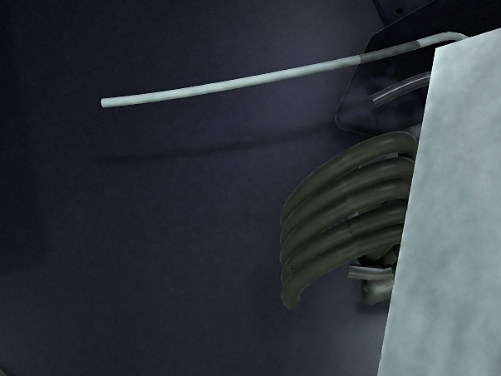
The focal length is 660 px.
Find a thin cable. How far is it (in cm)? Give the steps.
Pixel: (236, 84)
Endpoints: (102, 106), (466, 35)
Apparent size = √((466 - 102)² + (106 - 35)²) = 371 px
True size ≈ 22.8 cm
Distance from the camera = focal length · true size / apparent size = 660 · 22.8 / 371 = 40.6 cm
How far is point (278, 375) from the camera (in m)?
0.383
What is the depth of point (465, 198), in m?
0.139
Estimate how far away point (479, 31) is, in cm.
45.7
